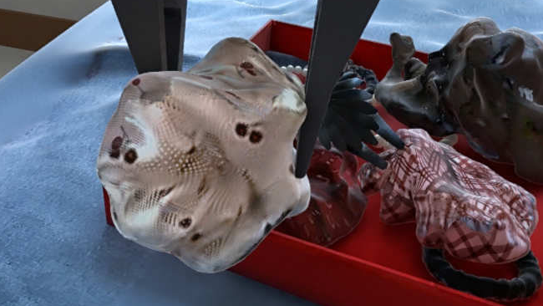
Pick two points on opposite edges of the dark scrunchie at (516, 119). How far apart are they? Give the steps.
Actual size ≈ 7.3 cm
Edges: (461, 135), (508, 28)
Apparent size = √((508 − 461)² + (135 − 28)²) = 117 px
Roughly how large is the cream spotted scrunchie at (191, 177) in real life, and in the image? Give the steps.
Actual size ≈ 6.6 cm
Edges: (110, 203), (303, 120)
Apparent size = √((303 − 110)² + (203 − 120)²) = 210 px
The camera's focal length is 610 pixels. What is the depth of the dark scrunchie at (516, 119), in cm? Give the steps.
Distance = focal length × actual size ÷ apparent size = 610 × 7.3 ÷ 117 = 38.1 cm
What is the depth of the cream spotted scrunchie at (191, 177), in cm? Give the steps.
Distance = focal length × actual size ÷ apparent size = 610 × 6.6 ÷ 210 = 19.2 cm
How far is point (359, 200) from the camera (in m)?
0.348
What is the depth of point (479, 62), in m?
0.355
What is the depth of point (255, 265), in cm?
31.7
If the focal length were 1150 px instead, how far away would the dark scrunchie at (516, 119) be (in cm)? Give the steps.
Distance = focal length × actual size ÷ apparent size = 1150 × 7.3 ÷ 117 = 71.8 cm
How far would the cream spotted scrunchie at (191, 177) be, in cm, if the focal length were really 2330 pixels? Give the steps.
Distance = focal length × actual size ÷ apparent size = 2330 × 6.6 ÷ 210 = 73.2 cm
